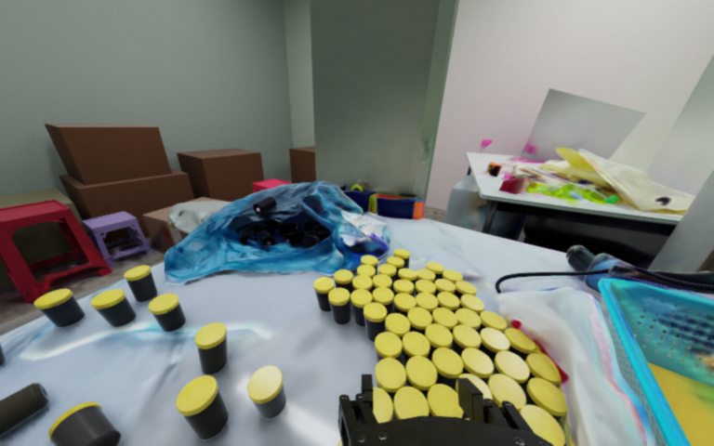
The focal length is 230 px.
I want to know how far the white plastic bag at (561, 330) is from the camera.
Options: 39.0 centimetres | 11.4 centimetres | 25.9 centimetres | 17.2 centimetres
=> 25.9 centimetres
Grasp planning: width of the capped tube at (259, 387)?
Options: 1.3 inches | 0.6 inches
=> 1.3 inches
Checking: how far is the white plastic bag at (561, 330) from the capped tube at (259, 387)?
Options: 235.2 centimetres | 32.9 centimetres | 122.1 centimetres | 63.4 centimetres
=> 32.9 centimetres
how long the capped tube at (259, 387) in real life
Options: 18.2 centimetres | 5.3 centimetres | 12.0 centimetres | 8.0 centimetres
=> 5.3 centimetres
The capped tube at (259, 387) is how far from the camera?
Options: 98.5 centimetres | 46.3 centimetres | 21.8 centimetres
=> 21.8 centimetres
